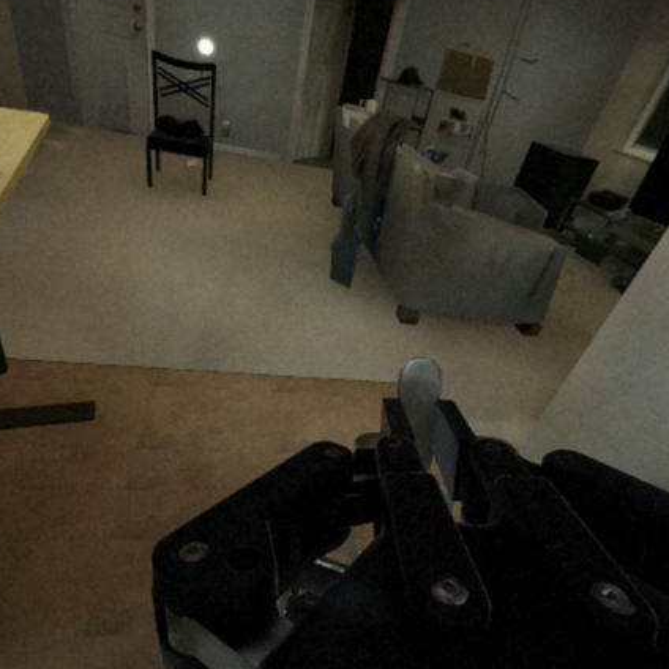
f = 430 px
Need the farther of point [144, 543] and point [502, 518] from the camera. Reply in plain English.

Point [144, 543] is farther.

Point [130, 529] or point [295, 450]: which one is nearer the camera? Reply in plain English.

That would be point [130, 529].

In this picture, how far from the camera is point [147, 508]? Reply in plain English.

1157 mm from the camera.

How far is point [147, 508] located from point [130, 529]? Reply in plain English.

About 69 mm, straight-line.

